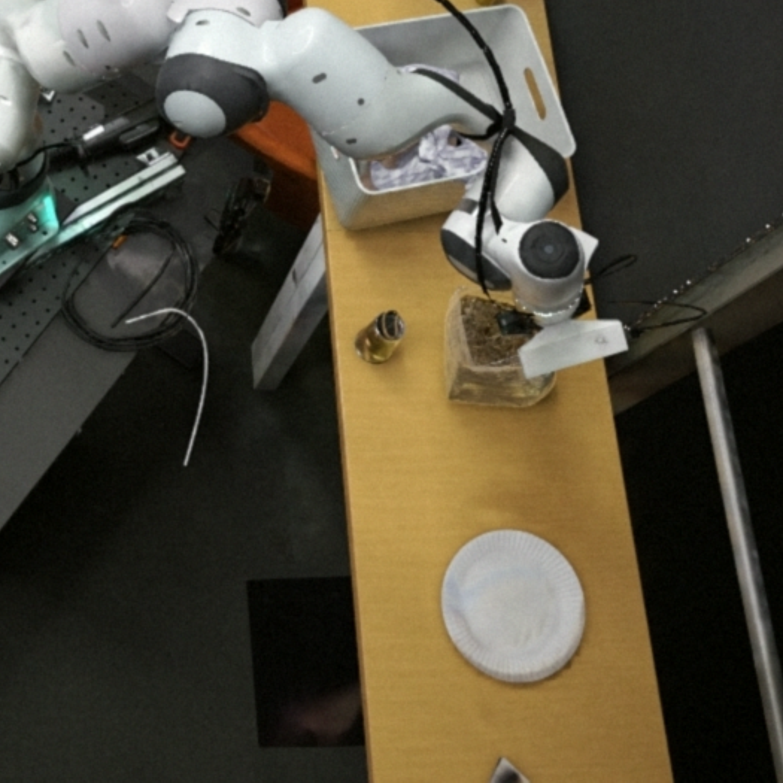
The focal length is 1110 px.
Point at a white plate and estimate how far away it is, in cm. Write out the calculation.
Position in the image: (507, 624)
Endpoints: (513, 531), (513, 681)
Size in pixels = 681 − 531 = 150 px
Real size ≈ 22.3 cm
Depth = focal length × real size ÷ size in pixels = 1110 × 22.3 ÷ 150 = 165.0 cm
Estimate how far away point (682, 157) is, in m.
1.678
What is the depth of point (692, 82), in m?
1.649
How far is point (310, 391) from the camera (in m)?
2.538
